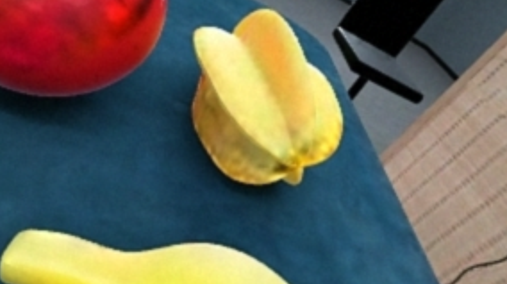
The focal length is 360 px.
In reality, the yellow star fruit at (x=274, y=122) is 7.0 centimetres wide.
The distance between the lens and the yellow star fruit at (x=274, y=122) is 14.1 centimetres.
